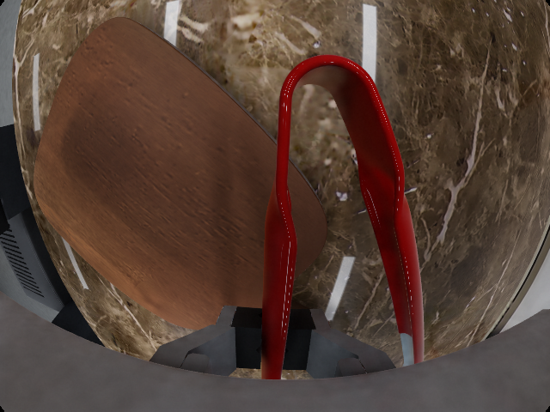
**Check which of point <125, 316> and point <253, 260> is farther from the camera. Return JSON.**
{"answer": "point <125, 316>"}

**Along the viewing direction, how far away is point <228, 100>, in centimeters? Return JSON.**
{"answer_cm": 12.6}

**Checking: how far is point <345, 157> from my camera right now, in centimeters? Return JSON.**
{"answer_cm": 15.5}

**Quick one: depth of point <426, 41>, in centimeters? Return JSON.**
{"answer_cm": 11.6}

